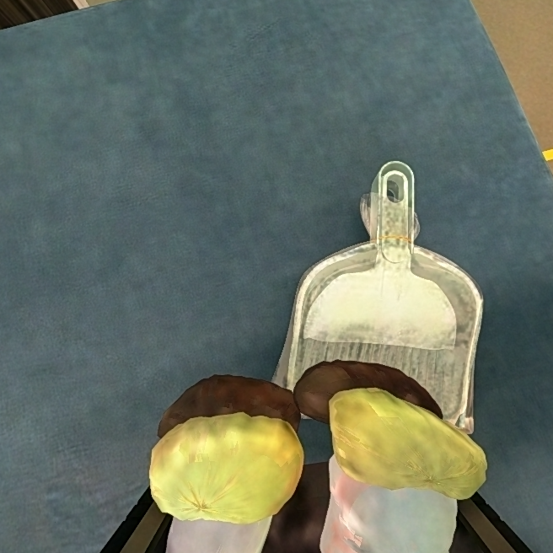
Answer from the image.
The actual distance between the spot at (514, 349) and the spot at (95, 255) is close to 0.39m.
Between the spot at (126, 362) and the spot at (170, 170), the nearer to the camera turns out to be the spot at (126, 362).
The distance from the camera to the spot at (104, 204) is 0.23m.
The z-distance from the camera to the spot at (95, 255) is 0.22m.
